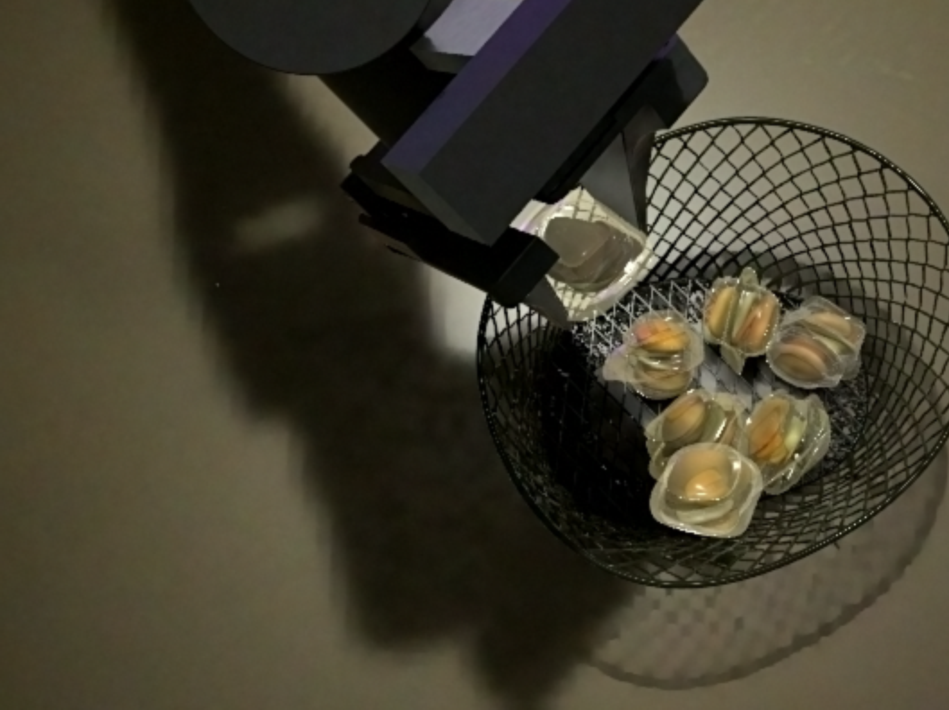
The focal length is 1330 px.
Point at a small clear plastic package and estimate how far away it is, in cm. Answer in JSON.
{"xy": [648, 348], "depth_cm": 58.9}
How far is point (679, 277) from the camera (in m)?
0.63
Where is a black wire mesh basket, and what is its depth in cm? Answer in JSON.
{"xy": [558, 477], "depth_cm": 60.8}
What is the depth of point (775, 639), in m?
0.59
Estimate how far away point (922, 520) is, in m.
0.60
